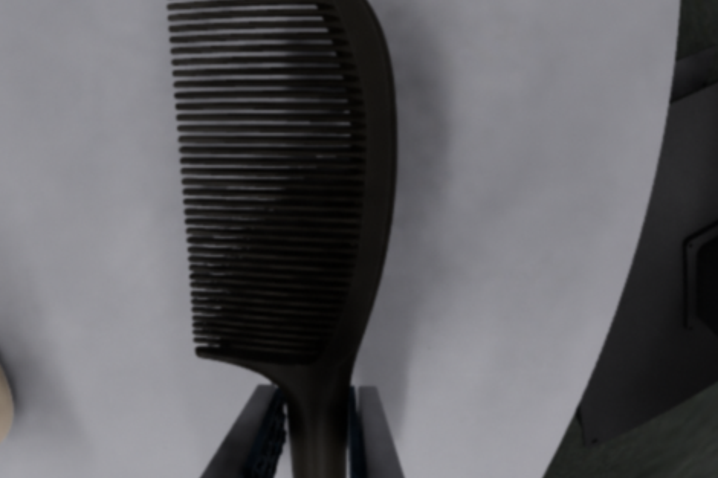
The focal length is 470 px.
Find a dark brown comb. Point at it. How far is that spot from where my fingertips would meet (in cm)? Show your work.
Where the fingertips would meet: pixel (317, 414), depth ≈ 13.2 cm
Dark brown comb: pixel (269, 326), depth ≈ 11.7 cm
Ahead = object depth - fingertip depth = 11.7 - 13.2 = -1.5 cm
Right of the fingertips ≈ -1.1 cm
Down from the fingertips ≈ -3.4 cm
Total distance = sqrt(ahead^2 + right^2 + down^2) = sqrt((-1.5)^2 + (-1.1)^2 + (-3.4)^2) = 3.9 cm
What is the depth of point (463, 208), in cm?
15.3
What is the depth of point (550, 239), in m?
0.155
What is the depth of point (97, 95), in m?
0.145
